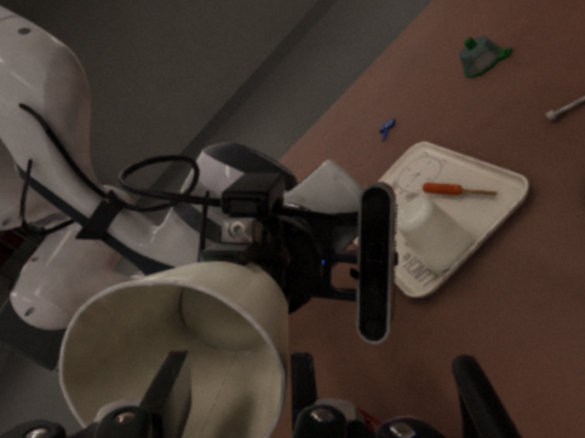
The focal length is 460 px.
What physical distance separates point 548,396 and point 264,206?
0.362 m

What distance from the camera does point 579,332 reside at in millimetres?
453

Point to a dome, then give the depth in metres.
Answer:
(480, 55), 0.860 metres

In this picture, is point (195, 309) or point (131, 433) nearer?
point (131, 433)

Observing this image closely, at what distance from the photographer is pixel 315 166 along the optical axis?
1.178 meters

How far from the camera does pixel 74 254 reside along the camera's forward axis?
25.92 inches

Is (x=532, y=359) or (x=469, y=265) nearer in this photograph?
(x=532, y=359)

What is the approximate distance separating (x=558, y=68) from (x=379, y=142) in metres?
0.366

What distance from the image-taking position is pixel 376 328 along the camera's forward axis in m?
0.349

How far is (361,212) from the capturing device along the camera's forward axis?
0.344 m

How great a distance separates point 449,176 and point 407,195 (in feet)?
0.264

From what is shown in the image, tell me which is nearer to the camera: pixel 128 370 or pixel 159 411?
pixel 159 411

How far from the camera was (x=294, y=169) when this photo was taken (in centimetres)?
126.5

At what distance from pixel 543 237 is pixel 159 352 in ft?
1.628

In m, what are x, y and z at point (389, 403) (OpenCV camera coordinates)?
(0.118, 0.226, 0.560)

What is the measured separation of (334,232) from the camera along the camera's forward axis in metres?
0.393

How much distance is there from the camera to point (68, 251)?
25.89 inches

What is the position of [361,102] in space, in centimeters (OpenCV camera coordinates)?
(18.3, -31.0, 122.2)
